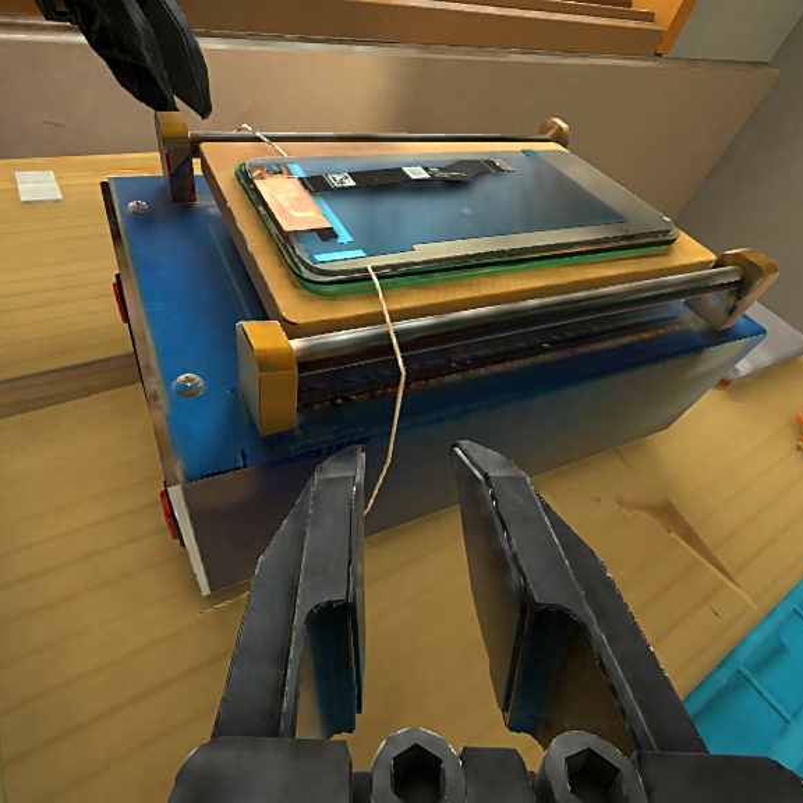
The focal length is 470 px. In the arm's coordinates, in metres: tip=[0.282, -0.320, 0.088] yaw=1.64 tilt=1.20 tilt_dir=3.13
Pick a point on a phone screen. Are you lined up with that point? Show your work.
Phone screen: at (384, 215)
Spot straight below the gripper: (339, 597)
Offset right in the image ~ -0.006 m, ignoring height (the point only appears right of the landing spot because of the viewpoint)
Offset up in the image ~ 0.089 m
Image right, in the arm's axes = (cos(yaw), sin(yaw)) = (cos(1.64), sin(1.64)) = (-0.069, 0.998)
Image up, in the arm's axes = (-sin(yaw), cos(yaw)) = (-0.998, -0.069)
Move = offset right * image right + offset up * image up = -0.006 * (-0.069, 0.998) + 0.089 * (-0.998, -0.069) = (-0.088, -0.012) m
Goal = tip + move = (0.282, -0.320) + (-0.088, -0.012) = (0.194, -0.332) m
Distance to move = sqrt((-0.088)**2 + (-0.012)**2) = 0.089 m
Lined up (within 0.02 m)? 0.089 >= 0.02, so no
